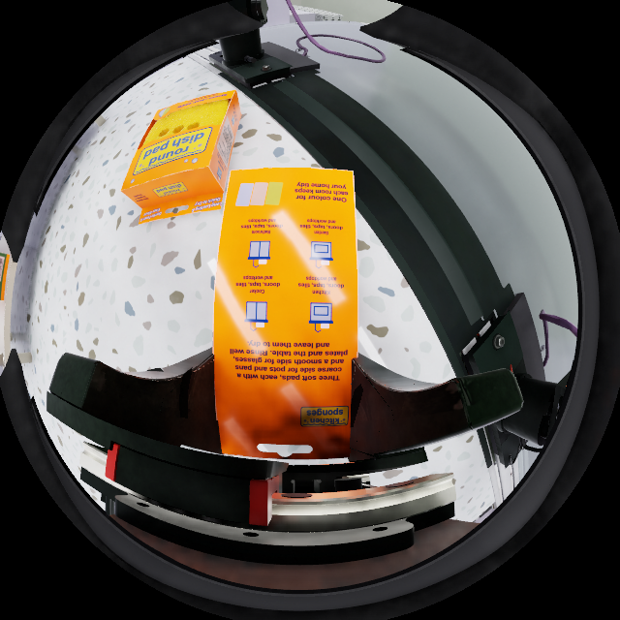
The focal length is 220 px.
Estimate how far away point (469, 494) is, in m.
0.169
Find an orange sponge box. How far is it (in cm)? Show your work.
Position in the image: (287, 236)
Edge pixels: (213, 313), (358, 313)
Size in the image = 358 - 213 = 145 px
Real size ≈ 7.0 cm
Distance from the camera = focal length · real size / size in the image = 220 · 7.0 / 145 = 10.6 cm
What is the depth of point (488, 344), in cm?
15.4
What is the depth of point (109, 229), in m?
0.168
